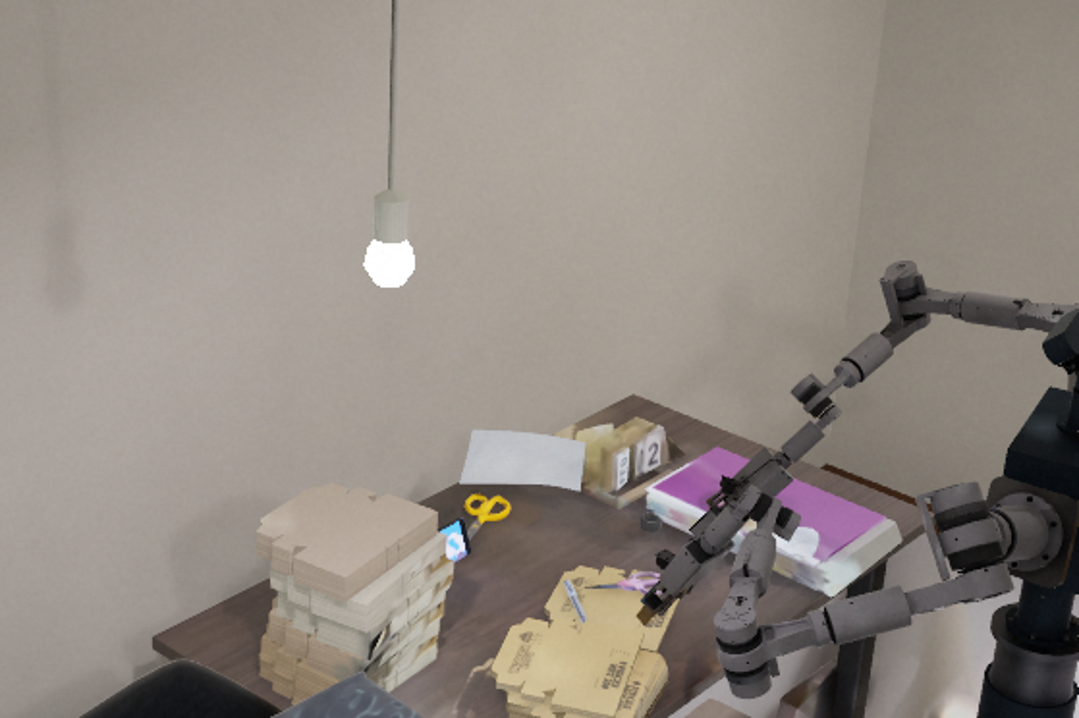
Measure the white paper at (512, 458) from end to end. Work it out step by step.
Physical size ≈ 24.3 cm
Edges: (467, 456), (582, 463)
Apparent size = √((582 - 467)² + (463 - 456)²) = 115 px
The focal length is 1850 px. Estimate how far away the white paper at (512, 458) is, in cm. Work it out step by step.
Distance from the camera = focal length × physical size / apparent size = 1850 × 24.3 / 115 = 390.9 cm
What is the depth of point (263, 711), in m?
2.896
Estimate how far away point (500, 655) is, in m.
3.107
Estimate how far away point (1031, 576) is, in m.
2.802
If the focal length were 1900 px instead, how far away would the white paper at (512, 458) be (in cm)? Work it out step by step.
Distance from the camera = focal length × physical size / apparent size = 1900 × 24.3 / 115 = 401.5 cm
